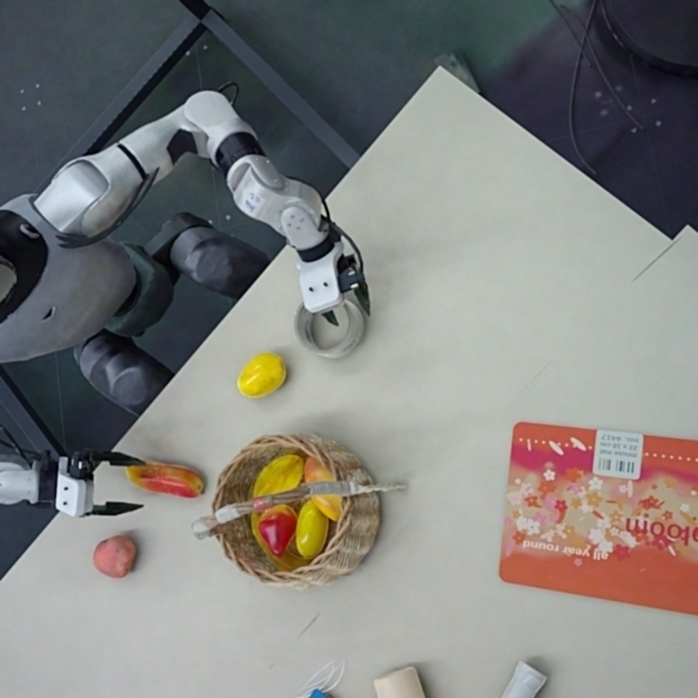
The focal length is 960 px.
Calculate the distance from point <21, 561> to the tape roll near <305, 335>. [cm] 58 centimetres
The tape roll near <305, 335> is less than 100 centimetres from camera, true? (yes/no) No
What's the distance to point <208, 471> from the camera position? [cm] 139 centimetres
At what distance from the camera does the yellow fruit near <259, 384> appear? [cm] 132 centimetres
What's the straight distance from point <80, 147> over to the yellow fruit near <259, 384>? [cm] 129 centimetres
